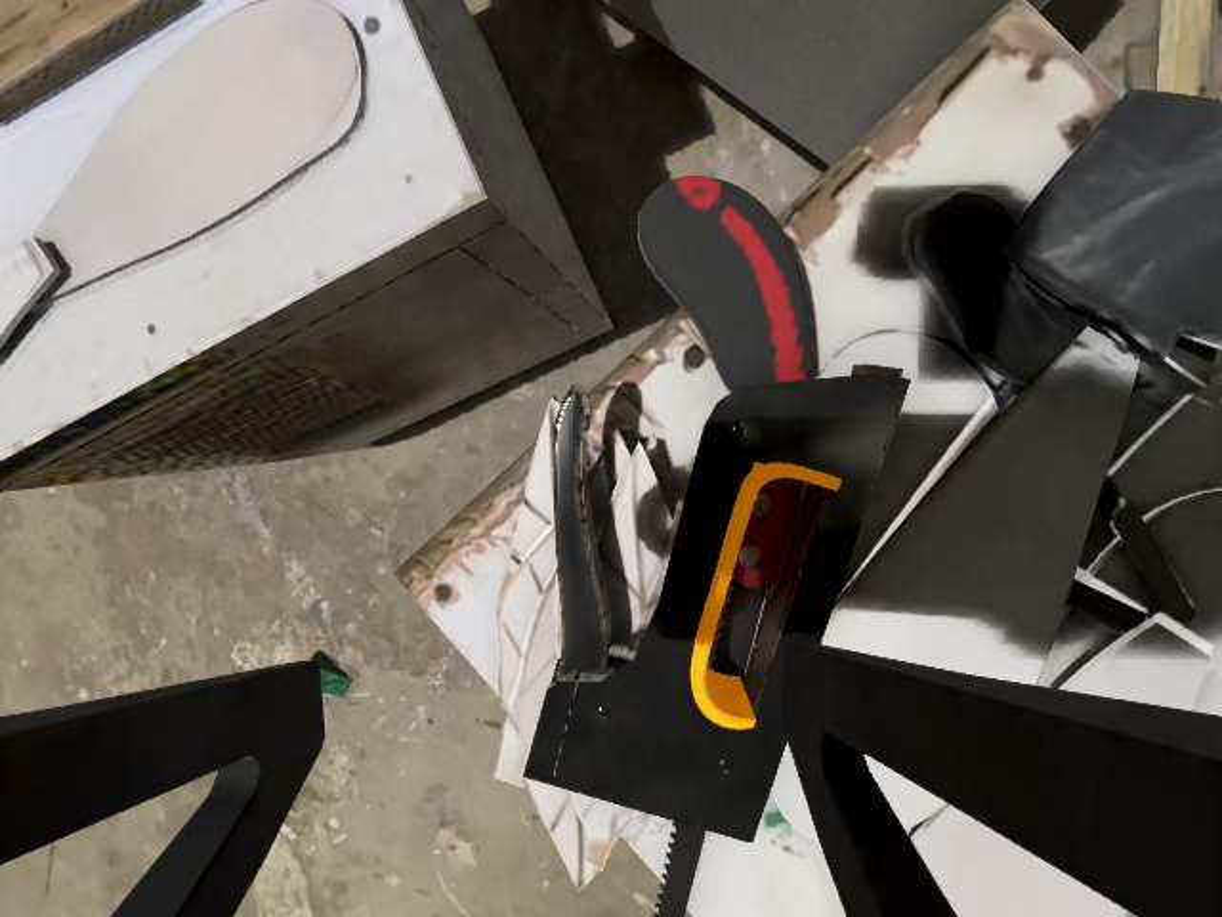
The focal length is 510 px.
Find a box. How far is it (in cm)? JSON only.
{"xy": [218, 358], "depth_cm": 23.1}
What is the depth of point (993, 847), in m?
0.180
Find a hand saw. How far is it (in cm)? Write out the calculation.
Location: (720, 228)
Edge pixels: (686, 313), (790, 246)
Span in the image = √((790 - 686)² + (313 - 246)²) = 124 px
Actual span ≈ 4.0 cm
Depth = focal length · actual span / span in the image = 510 · 4.0 / 124 = 16.5 cm
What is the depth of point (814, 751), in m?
0.068
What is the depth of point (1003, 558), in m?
0.172
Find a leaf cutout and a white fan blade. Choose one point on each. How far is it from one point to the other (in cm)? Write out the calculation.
Leaf cutout: at (508, 621), depth ≈ 20.5 cm
White fan blade: at (262, 81), depth ≈ 20.4 cm
Offset across the image ≈ 23.8 cm
Depth offset = 20.5 - 20.4 = 0.1 cm
Total distance = √(offset across the image² + depth offset²) = √(23.8² + 0.1²) = 23.8 cm
